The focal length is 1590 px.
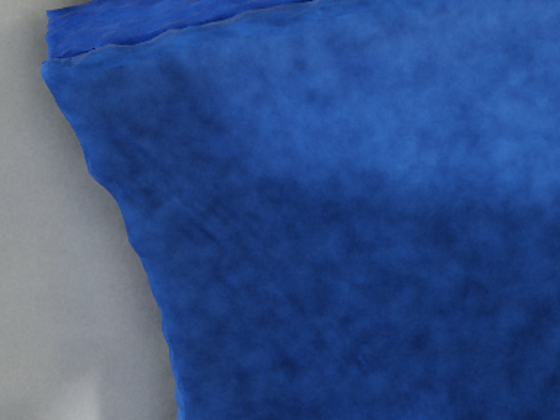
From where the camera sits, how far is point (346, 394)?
16.7 cm

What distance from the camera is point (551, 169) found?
162 millimetres

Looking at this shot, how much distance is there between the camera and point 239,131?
158 millimetres

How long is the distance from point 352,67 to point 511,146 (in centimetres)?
1.8

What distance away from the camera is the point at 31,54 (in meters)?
0.180

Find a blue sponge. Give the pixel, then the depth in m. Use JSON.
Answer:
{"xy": [340, 199], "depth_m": 0.161}

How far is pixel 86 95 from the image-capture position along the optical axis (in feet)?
0.510

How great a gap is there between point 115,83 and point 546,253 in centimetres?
4.7

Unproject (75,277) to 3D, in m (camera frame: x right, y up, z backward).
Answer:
(-0.024, -0.008, -0.189)

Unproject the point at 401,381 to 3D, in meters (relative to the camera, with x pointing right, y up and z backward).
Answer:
(0.013, -0.018, -0.168)

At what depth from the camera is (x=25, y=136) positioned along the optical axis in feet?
0.600

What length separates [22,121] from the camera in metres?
0.182

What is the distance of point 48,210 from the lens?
18.6 cm
